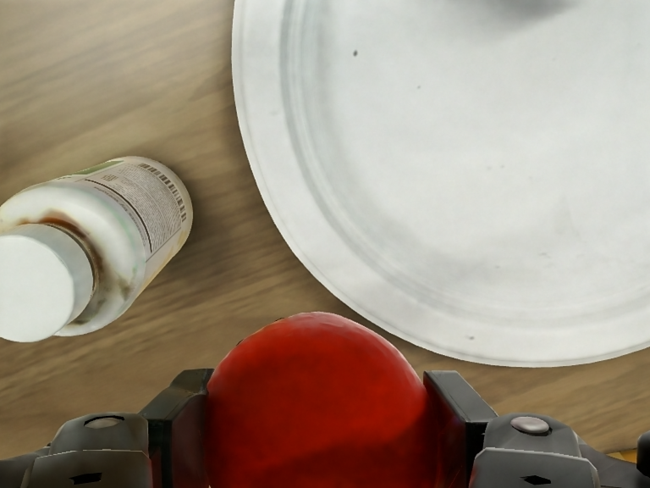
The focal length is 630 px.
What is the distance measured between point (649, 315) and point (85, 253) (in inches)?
7.60

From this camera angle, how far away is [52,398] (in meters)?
0.258

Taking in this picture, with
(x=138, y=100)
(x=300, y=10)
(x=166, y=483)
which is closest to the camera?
(x=166, y=483)

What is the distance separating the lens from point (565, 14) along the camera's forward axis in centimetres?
22.1

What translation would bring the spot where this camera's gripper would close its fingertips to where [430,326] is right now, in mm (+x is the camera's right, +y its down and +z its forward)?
(39, -6, 96)

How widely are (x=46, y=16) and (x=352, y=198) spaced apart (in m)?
0.127

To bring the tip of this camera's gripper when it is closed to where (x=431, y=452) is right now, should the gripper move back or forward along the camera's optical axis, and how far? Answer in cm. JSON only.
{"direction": "back", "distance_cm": 2.6}

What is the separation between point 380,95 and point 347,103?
12 millimetres

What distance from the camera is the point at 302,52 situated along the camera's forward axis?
213mm

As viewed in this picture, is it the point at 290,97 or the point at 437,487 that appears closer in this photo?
the point at 437,487

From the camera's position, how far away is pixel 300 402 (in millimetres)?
104

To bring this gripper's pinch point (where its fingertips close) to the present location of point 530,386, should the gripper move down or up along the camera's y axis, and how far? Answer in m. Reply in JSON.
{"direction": "down", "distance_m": 0.023}

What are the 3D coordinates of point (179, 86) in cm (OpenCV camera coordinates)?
(-5.3, -5.7, 22.8)

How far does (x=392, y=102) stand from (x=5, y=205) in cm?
13.2

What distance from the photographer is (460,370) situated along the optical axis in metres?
0.255

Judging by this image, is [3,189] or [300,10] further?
[3,189]

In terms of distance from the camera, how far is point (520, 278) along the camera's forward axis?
242 millimetres

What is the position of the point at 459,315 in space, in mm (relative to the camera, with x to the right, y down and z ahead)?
(50, 26, 230)

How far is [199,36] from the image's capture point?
8.81 inches

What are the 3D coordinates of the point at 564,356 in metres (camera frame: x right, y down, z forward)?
(0.088, 0.041, 0.231)

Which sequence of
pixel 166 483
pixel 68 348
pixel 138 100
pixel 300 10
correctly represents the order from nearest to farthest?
pixel 166 483 < pixel 300 10 < pixel 138 100 < pixel 68 348

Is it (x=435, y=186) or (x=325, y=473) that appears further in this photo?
(x=435, y=186)

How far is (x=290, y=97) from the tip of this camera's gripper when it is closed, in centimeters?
11.7

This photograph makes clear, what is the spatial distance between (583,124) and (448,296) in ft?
0.263

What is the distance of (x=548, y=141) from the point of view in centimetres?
23.1

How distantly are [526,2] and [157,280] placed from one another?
0.560 feet

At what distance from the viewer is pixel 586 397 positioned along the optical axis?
259 mm
